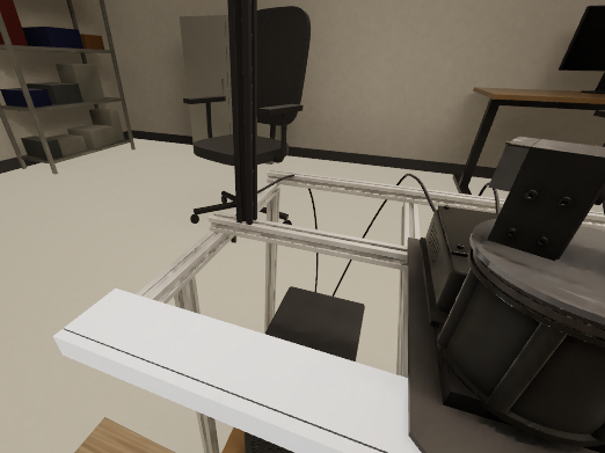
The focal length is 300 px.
deeper object, the surface at (234, 436) vs the surface at (429, 416): surface at (234, 436)
deeper object, the surface at (118, 441) vs the surface at (334, 299): surface at (334, 299)
deeper object, the surface at (546, 308) vs the surface at (285, 299): surface at (285, 299)
range the surface at (429, 416) to the surface at (285, 299) (centimeters): 45.2
range to the surface at (516, 440) (centimeters): 15.9
